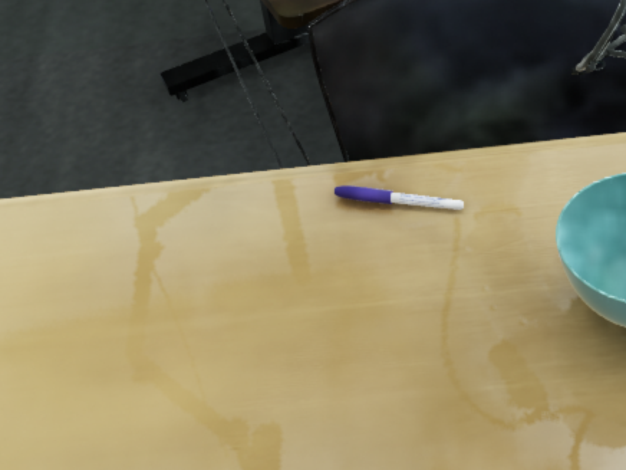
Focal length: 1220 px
(1) From the camera, how far is the spot at pixel 493,245 in meters?
Solution: 1.26 m.
(2) How far does the spot at pixel 170,108 lie from the point of view of this shot in meters?
Solution: 2.72 m.
(3) what depth is the spot at pixel 290,56 at
Use meters.
Solution: 2.79 m.
(4) Tell me the distance from the camera to the spot at pixel 16,243. Use meters.
Solution: 1.36 m.
(5) What's the as-the-crow-flies distance from the spot at pixel 170,108 to the spot at pixel 117,246 in meters?
Solution: 1.43 m.
(6) Tell me the distance from the viewpoint to the spot at pixel 411,9. Use meters.
Solution: 1.38 m.
